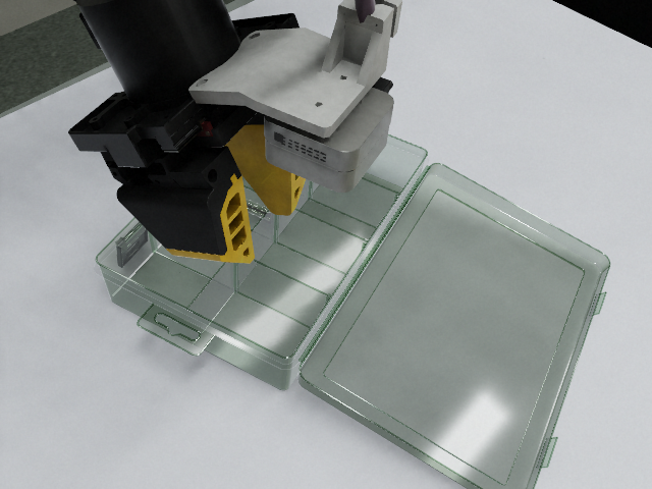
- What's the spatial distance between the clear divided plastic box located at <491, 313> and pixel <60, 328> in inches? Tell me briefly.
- It comes to 10.1 in.
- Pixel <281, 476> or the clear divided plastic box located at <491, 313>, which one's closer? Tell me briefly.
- The nearer one is pixel <281, 476>.
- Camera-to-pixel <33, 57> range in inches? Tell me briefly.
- 63.9 in.
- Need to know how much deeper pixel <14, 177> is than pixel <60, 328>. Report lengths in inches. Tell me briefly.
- Just about 3.0 in.
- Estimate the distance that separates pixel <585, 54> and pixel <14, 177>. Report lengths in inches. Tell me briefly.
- Around 19.3 in.
